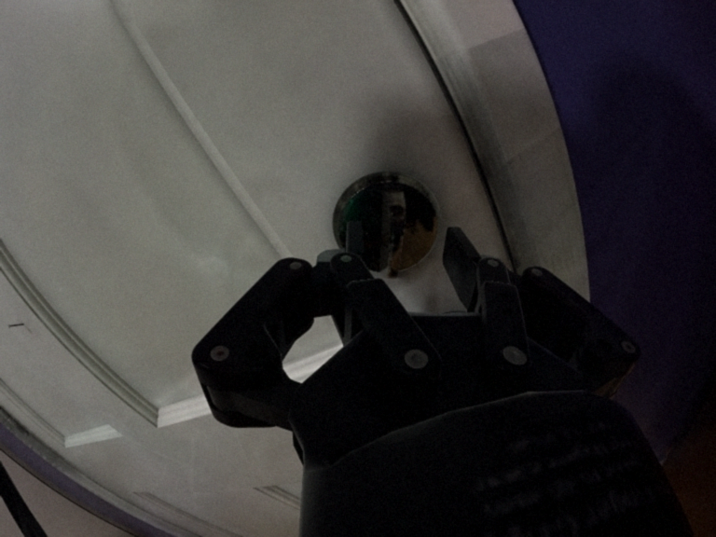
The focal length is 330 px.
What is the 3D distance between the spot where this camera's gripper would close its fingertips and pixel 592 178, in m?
0.137

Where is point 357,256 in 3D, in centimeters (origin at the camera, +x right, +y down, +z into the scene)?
(0.0, -0.4, 12.4)

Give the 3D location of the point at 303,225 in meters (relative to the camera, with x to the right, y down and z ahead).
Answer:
(-0.032, -0.025, 0.191)

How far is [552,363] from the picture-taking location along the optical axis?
0.266ft

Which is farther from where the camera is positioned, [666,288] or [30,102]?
[666,288]

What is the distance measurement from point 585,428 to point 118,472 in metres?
0.713

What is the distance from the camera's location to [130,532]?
78.8 cm

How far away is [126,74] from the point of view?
0.149 m

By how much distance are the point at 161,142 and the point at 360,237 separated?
14.4 cm

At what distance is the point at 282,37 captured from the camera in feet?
0.447

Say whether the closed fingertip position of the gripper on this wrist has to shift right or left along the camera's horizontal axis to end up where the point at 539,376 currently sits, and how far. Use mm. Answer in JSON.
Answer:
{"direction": "right", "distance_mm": 25}

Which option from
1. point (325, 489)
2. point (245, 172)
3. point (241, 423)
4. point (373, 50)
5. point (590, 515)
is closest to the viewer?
point (590, 515)

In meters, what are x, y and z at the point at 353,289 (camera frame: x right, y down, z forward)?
(-0.001, 0.006, 0.098)

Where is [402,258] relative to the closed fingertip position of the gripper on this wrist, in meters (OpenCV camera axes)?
(0.003, 0.009, 0.023)

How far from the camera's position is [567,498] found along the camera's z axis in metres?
0.026

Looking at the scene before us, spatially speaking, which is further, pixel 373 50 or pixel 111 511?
pixel 111 511

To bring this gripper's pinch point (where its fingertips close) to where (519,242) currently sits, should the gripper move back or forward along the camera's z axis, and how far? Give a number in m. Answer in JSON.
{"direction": "forward", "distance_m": 0.021}

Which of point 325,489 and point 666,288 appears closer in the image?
point 325,489

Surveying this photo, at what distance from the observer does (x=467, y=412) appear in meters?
0.042

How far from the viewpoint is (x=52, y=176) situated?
17.6 cm

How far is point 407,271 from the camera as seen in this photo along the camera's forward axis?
210 millimetres

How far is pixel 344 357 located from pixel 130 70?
0.211 meters

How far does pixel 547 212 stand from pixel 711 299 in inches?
13.25

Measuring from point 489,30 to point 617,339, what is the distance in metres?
0.141

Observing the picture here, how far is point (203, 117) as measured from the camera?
6.10 inches

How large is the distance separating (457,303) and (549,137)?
126 mm

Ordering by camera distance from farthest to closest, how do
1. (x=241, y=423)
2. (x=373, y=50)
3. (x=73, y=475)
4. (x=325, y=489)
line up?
(x=73, y=475), (x=373, y=50), (x=241, y=423), (x=325, y=489)
